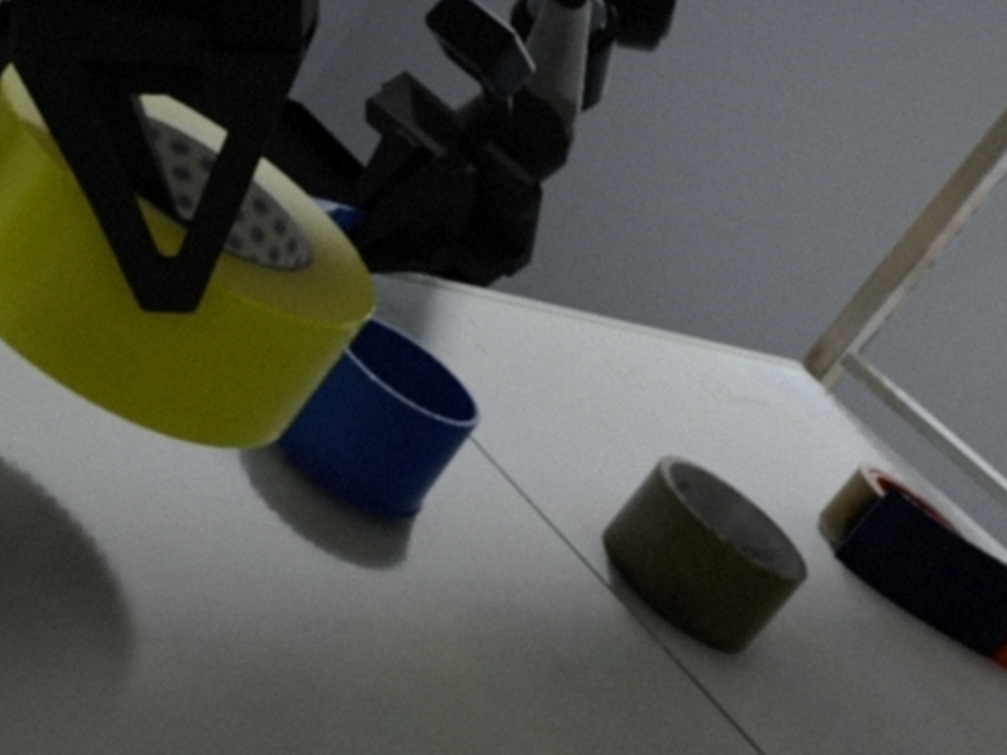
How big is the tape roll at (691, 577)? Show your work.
Actual size ≈ 8.5 cm
Edges: (630, 495), (774, 615)
Size in the image = √((774 - 630)² + (615 - 495)²) = 187 px
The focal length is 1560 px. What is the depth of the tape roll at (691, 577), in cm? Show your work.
Depth = focal length × actual size / size in the image = 1560 × 8.5 / 187 = 70.9 cm
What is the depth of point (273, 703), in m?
0.466
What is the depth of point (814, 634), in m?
0.817
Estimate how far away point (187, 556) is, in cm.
50.6
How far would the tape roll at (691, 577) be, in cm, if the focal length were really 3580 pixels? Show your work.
Depth = focal length × actual size / size in the image = 3580 × 8.5 / 187 = 162.7 cm
